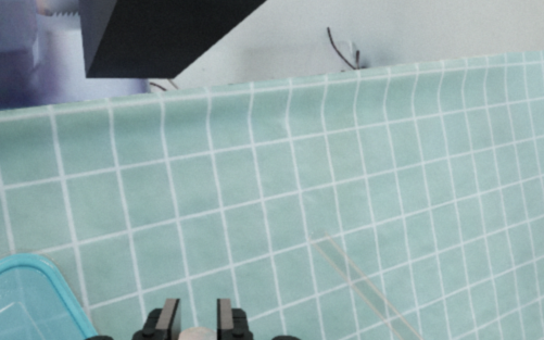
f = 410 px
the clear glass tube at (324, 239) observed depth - 369 mm
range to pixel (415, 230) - 453 mm
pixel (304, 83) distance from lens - 375 mm
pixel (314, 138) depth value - 394 mm
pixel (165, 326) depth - 166 mm
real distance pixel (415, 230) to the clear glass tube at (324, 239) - 133 mm
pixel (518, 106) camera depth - 554 mm
